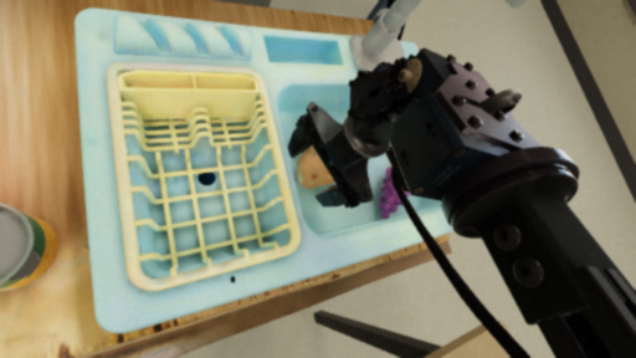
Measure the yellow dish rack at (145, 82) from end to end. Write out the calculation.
Physical size ≈ 18.1 cm
Endpoints: (192, 64), (216, 275)
Size in the image = sqrt((216 - 192)^2 + (275 - 64)^2) = 212 px
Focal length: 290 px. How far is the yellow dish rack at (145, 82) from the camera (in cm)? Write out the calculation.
Depth = focal length * physical size / size in the image = 290 * 18.1 / 212 = 24.8 cm
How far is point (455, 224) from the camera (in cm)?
11.4
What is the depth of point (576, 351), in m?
0.08
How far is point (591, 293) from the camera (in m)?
0.08
